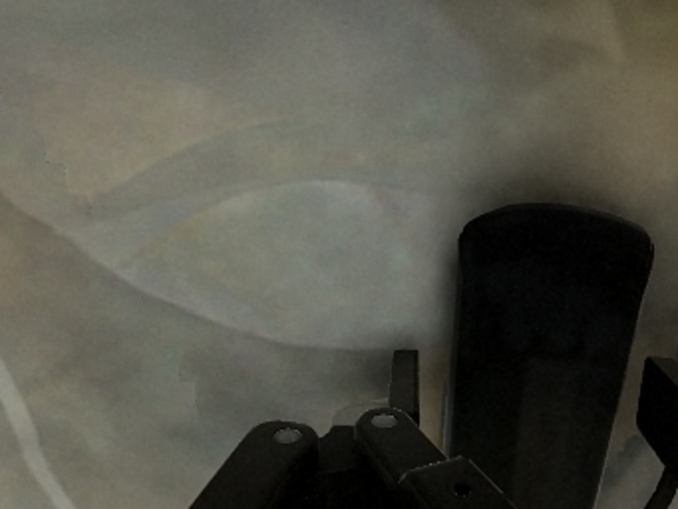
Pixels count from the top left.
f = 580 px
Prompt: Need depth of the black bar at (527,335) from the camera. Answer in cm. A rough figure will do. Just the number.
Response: 15

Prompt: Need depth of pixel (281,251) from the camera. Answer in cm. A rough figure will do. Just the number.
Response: 14

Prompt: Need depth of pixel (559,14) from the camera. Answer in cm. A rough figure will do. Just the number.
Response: 13

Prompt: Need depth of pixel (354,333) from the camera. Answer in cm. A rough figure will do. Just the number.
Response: 15

